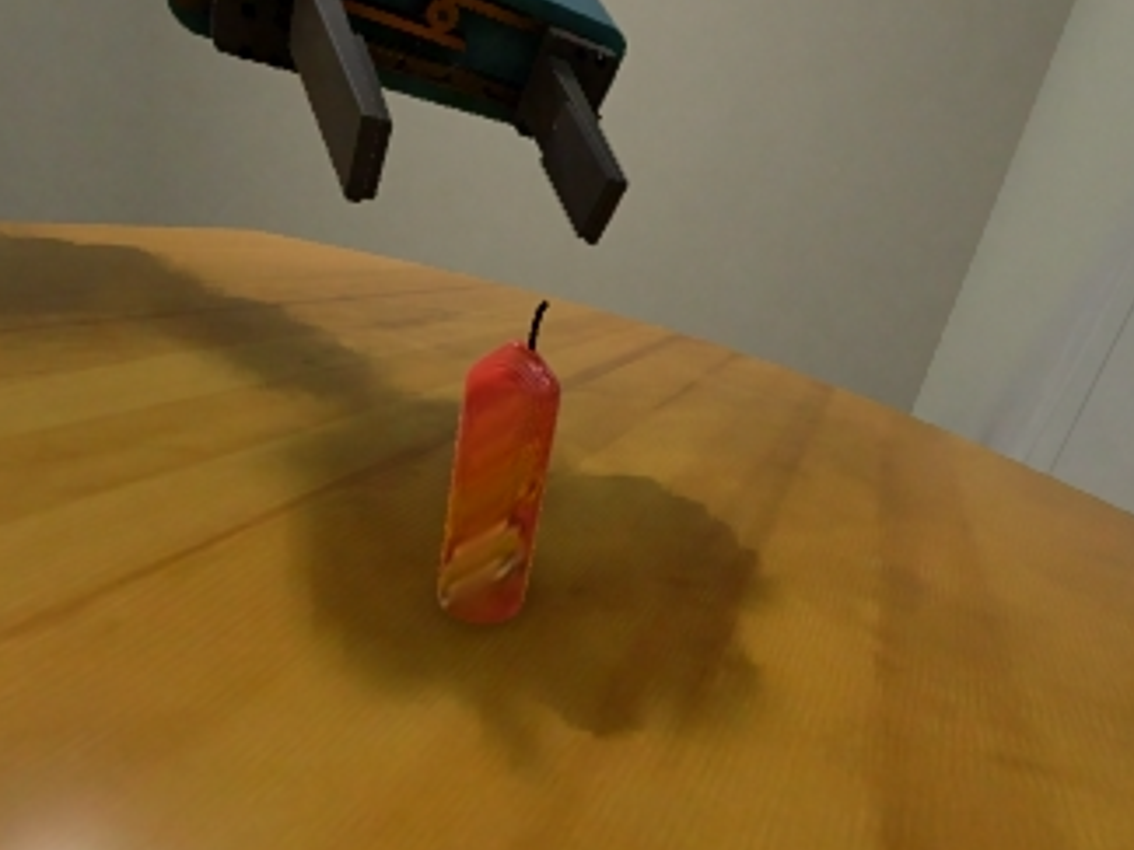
[request] So how far away from us is the candle in this picture?
(1) 7 inches
(2) 12 inches
[reply] (1)
[request] Report the longest visible dimension of the candle.
(1) 3 inches
(2) 7 inches
(3) 2 inches
(4) 1 inch
[reply] (1)
[request] Would the candle go between two walls 0.49 inches apart?
(1) Yes
(2) No
[reply] (2)
